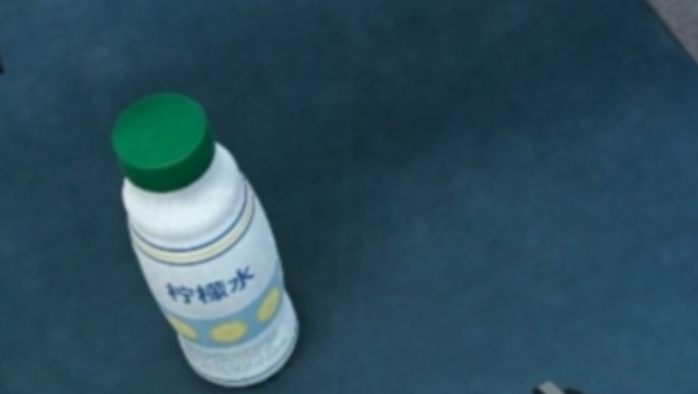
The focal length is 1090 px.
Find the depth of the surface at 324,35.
73.4 cm

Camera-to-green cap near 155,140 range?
44.6 cm

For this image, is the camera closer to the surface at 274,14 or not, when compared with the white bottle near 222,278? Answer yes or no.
no

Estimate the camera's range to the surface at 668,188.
63.6 cm

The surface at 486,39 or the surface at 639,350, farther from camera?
the surface at 486,39

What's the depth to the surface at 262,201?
66.1 cm

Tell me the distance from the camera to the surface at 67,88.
73.1 cm

